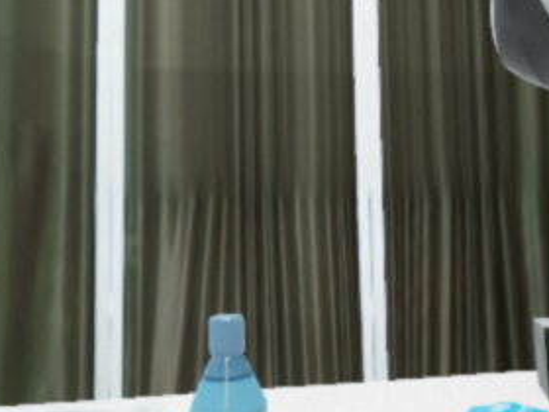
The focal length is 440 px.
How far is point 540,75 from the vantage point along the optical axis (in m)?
0.28

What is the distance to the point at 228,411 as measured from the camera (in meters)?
0.23

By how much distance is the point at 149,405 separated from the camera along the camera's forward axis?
531 mm

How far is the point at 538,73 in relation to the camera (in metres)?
0.28

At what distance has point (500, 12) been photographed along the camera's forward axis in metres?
0.28

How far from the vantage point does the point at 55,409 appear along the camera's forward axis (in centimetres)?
54.6

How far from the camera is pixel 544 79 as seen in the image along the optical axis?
0.28m

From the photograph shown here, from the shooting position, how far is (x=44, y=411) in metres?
0.55

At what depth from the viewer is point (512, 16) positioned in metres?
0.27
